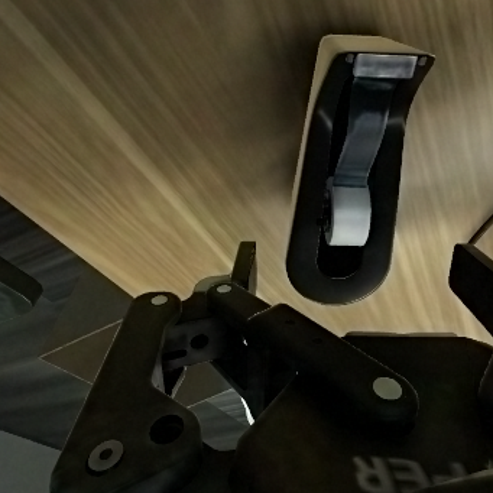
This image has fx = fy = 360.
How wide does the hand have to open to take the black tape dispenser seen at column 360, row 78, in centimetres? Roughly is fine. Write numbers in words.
six centimetres
